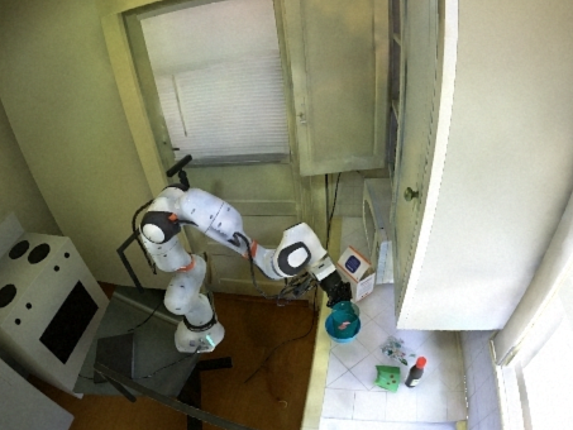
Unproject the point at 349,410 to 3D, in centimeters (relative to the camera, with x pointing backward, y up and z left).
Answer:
(-96.0, -64.4, -21.5)

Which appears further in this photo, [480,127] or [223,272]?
[223,272]

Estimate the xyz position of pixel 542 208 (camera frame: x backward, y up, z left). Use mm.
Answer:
(-528, 16, -508)

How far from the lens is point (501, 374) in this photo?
719 millimetres

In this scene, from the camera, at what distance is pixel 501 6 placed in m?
0.351

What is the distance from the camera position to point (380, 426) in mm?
927

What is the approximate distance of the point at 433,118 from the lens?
0.517m

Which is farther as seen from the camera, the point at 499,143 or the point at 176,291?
the point at 176,291

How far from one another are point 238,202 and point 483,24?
5.588 ft

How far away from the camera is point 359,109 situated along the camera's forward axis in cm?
132.3

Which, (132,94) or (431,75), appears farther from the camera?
(132,94)

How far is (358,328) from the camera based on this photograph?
3.397 ft

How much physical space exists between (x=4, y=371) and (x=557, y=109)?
2329 millimetres

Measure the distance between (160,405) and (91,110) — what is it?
1.867 meters

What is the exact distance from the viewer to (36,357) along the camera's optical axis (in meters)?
1.459

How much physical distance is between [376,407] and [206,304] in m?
0.723

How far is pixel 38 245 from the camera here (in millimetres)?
1743
